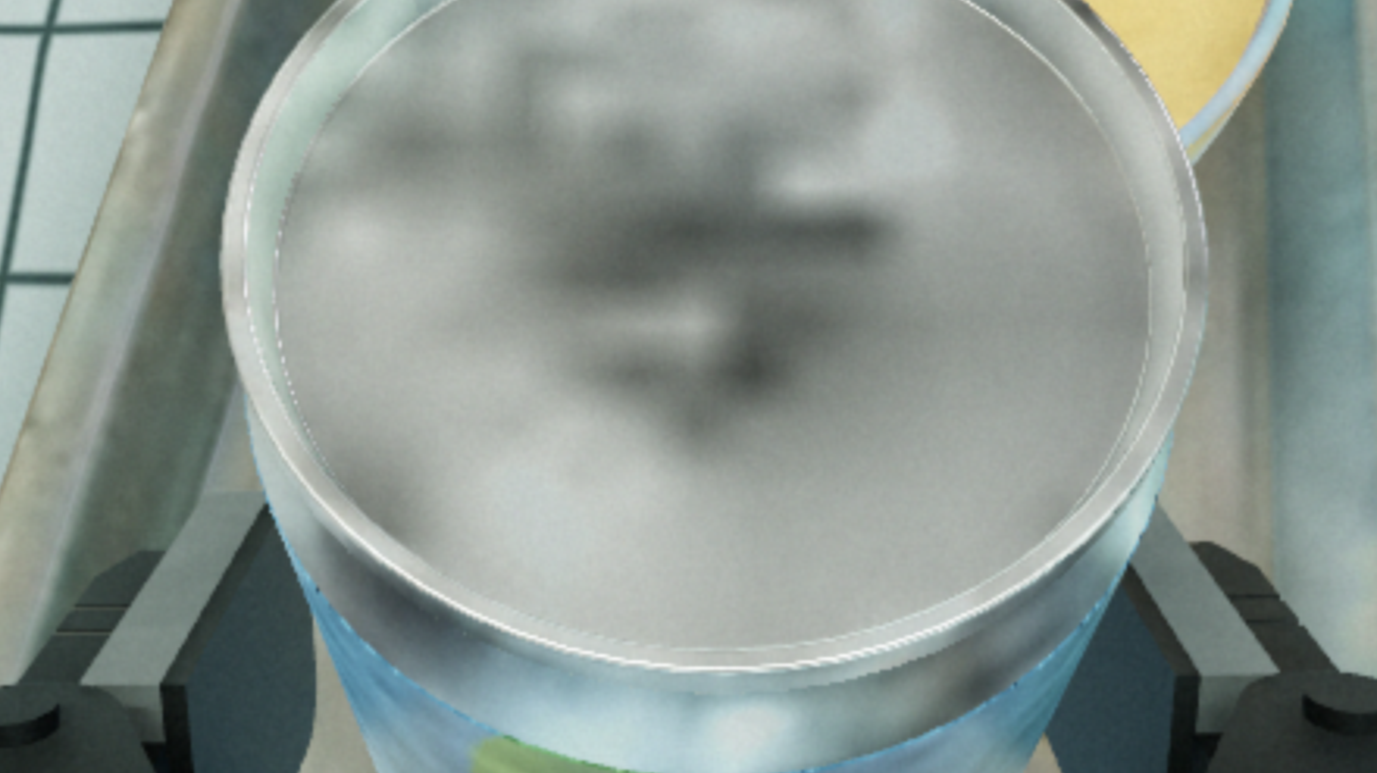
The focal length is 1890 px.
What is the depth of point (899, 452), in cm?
9.6
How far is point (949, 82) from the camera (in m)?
0.108
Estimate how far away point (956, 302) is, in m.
0.101
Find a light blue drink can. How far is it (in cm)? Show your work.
Pixel: (737, 555)
Endpoints: (263, 491), (1198, 362)
Span in pixels = √((1198 - 263)² + (491 - 362)²) = 944 px
Real span ≈ 4.8 cm
Depth = focal length · real span / span in pixels = 1890 · 4.8 / 944 = 9.6 cm
